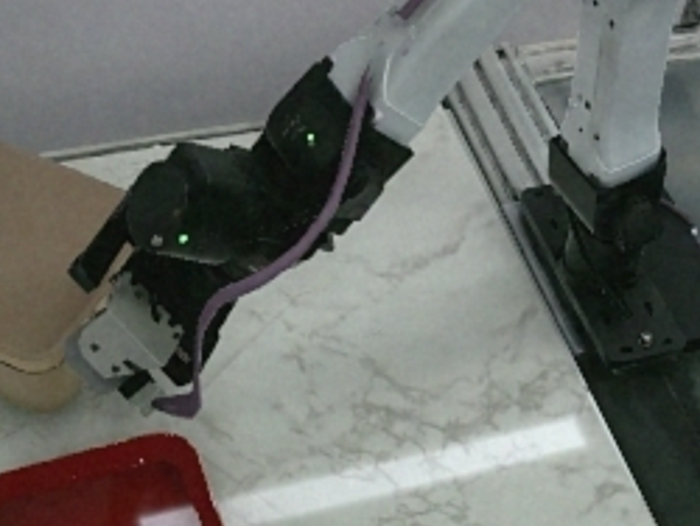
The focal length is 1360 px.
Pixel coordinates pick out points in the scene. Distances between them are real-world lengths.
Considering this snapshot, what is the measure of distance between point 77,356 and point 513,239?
459 mm

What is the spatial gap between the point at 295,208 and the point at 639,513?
36.8cm

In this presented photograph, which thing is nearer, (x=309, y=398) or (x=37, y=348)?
(x=37, y=348)

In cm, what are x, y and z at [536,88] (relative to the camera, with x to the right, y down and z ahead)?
(18.2, -17.1, 132.9)

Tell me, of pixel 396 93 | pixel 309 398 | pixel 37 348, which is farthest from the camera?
pixel 309 398

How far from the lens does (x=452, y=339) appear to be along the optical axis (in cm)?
110.9

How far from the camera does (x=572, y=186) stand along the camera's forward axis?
1.036 m

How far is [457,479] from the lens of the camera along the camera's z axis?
1019 millimetres

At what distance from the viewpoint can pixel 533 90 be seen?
4.323ft

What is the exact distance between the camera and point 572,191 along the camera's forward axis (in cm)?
104.0

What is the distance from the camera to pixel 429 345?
1.103m

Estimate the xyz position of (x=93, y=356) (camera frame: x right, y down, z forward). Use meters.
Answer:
(-0.164, 0.060, 0.870)

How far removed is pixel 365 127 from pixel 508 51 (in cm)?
56.7

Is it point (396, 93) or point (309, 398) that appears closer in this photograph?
point (396, 93)

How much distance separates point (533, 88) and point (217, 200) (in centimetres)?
58.1

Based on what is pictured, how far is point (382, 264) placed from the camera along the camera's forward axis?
1.159 metres

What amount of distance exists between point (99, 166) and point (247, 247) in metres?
0.387

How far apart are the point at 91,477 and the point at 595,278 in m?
0.416

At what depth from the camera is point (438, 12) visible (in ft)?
2.667

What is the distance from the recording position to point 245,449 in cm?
102.6

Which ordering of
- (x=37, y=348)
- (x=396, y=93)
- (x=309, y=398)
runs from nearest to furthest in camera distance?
(x=396, y=93)
(x=37, y=348)
(x=309, y=398)

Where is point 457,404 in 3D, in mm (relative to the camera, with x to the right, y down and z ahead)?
(85, 111, 1066)
